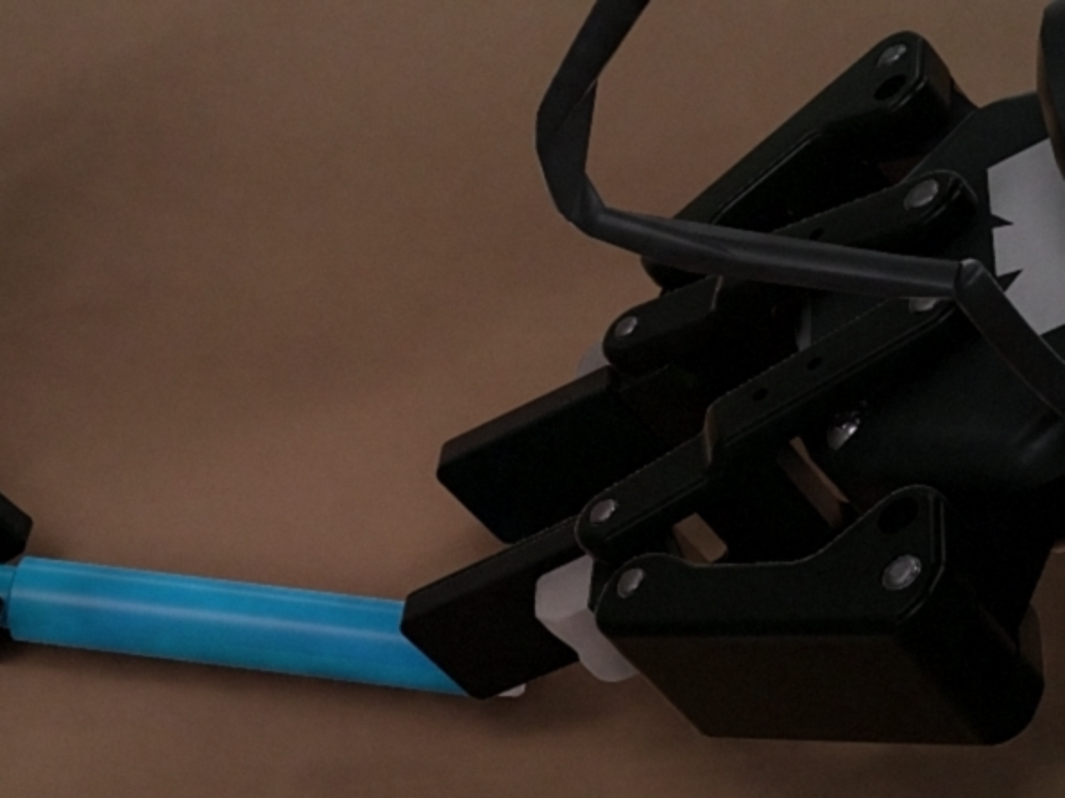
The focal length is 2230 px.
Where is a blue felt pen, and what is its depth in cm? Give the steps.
Location: (51, 611)
Opposite edges: (208, 663), (218, 579)
Apparent span = sqrt((218 - 208)^2 + (663 - 579)^2) = 85 px
Physical span ≈ 1.5 cm
Depth = focal length * physical span / apparent span = 2230 * 1.5 / 85 = 39.4 cm
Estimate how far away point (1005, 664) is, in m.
0.282
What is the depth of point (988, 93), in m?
0.533
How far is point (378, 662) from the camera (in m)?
0.387
